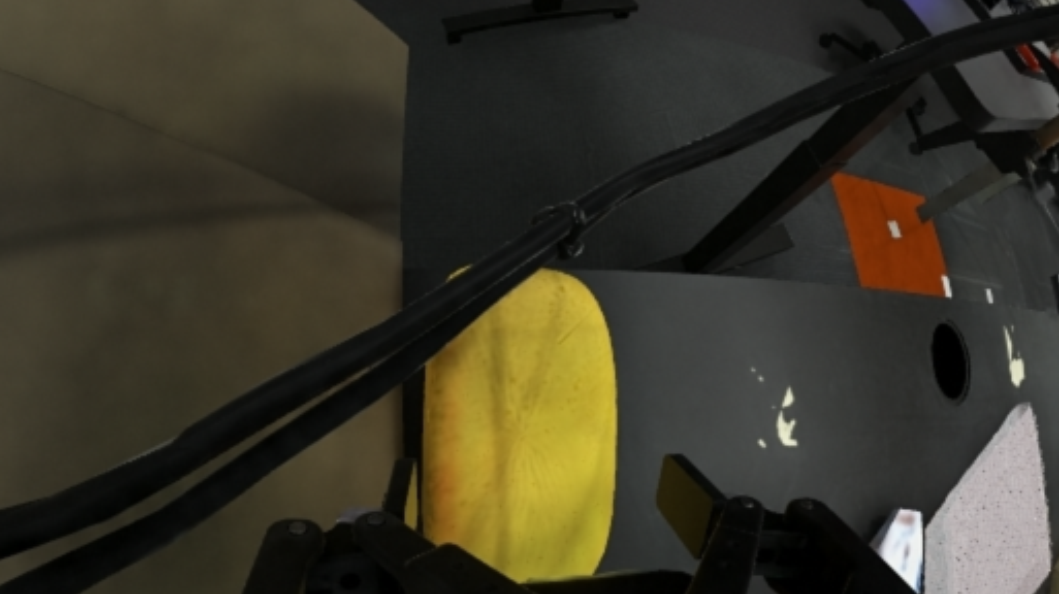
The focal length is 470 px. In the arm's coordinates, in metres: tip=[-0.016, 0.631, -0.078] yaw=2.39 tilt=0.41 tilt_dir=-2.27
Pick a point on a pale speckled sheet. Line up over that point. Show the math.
Pale speckled sheet: at (956, 570)
Going straight down, the gripper lands at: (535, 467)
Gap right in the picture ≈ 0.400 m
Gap up in the picture ≈ -0.130 m
Picture right, in the arm's axes = (cos(yaw), sin(yaw)) = (cos(2.39), sin(2.39)) = (-0.731, 0.683)
Picture up, in the arm's axes = (-sin(yaw), cos(yaw)) = (-0.683, -0.731)
Move = gap right * picture right + gap up * picture up = 0.400 * (-0.731, 0.683) + (-0.130) * (-0.683, -0.731) = (-0.204, 0.368) m
Target = tip + move = (-0.016, 0.631) + (-0.204, 0.368) = (-0.220, 0.999) m
Length of the move = sqrt((-0.204)^2 + 0.368^2) = 0.421 m
Lined up before the move (within 0.02 m)? 0.421 >= 0.02, so no
